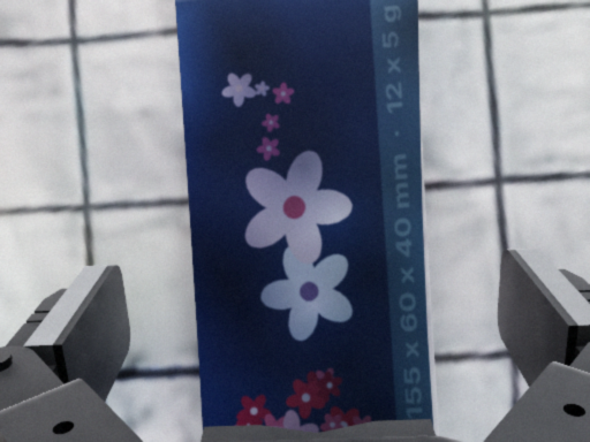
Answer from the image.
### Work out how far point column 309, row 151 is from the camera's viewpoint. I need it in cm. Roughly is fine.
14

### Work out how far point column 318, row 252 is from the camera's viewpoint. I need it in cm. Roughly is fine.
14

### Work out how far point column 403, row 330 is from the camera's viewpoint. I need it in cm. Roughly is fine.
14

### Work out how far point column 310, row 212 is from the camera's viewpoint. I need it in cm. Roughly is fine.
14

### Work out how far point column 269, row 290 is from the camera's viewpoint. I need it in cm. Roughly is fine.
14

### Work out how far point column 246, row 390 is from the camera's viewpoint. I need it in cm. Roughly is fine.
14

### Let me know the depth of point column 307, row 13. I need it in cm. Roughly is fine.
14

